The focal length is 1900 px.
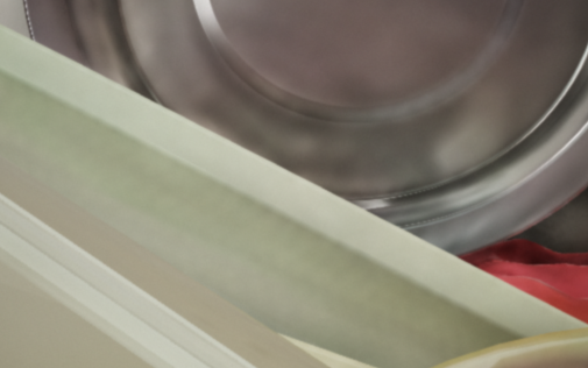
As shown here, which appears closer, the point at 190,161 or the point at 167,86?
the point at 190,161

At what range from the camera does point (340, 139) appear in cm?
48.1

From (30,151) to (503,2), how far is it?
137 millimetres

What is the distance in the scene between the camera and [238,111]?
48.4 cm

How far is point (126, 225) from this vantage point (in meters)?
0.42

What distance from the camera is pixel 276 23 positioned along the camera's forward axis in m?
0.49

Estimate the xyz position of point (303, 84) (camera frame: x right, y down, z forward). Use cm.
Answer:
(0.2, -2.5, 48.3)

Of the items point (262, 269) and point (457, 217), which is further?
point (457, 217)

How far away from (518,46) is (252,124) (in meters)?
0.07

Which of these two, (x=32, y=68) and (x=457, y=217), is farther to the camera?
(x=457, y=217)

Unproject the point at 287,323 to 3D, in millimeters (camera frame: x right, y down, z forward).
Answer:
(-2, 31, 419)

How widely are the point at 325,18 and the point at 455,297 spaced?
0.12 m

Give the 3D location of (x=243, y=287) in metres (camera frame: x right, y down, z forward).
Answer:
(-0.011, 0.023, 0.417)

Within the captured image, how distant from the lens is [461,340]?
1.311 feet

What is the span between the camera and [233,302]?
0.42 m

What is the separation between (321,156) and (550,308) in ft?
0.34

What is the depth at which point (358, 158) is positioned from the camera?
47.9 centimetres

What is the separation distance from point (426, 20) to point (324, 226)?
0.11 m

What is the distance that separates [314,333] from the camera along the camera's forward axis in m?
0.42

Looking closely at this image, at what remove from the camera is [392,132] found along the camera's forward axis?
0.48 metres

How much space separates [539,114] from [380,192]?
4.5 centimetres
